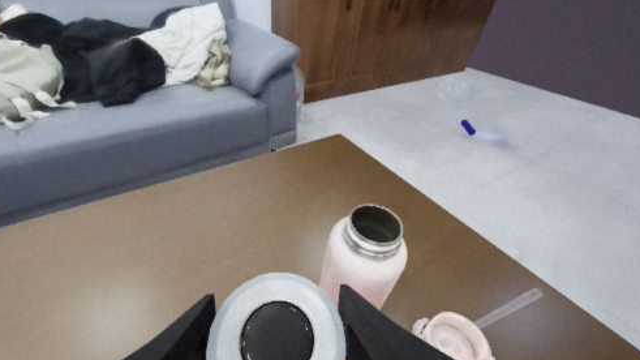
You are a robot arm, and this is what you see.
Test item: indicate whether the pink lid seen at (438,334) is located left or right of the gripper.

Right.

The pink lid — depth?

0.328 metres.

